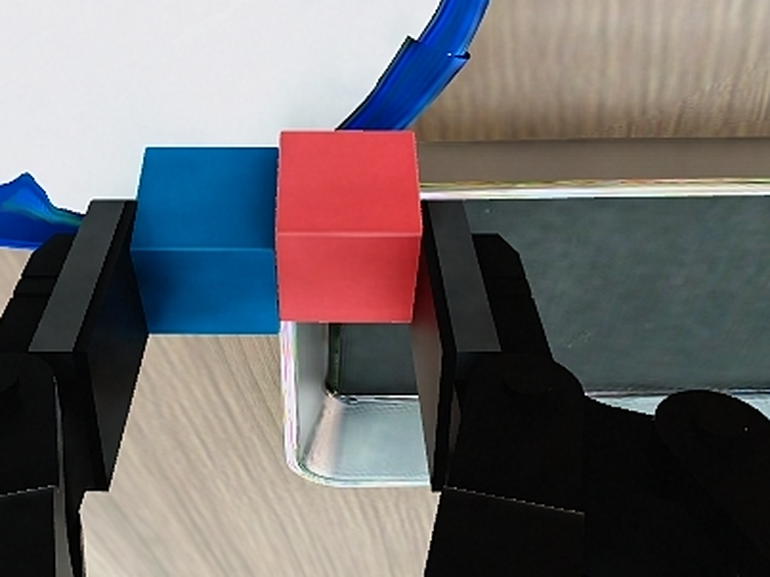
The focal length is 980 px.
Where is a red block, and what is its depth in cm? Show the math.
Position in the image: (350, 216)
Endpoints: (348, 130), (348, 322)
Span in pixels = 322 − 130 = 192 px
Real span ≈ 2.8 cm
Distance from the camera = focal length × real span / span in pixels = 980 × 2.8 / 192 = 14.3 cm
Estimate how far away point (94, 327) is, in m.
0.11
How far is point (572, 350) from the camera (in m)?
0.29
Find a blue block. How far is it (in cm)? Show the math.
Position in the image: (216, 193)
Endpoints: (205, 147), (205, 334)
Span in pixels = 334 − 147 = 187 px
Real span ≈ 2.8 cm
Distance from the camera = focal length × real span / span in pixels = 980 × 2.8 / 187 = 14.7 cm
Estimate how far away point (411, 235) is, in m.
0.13
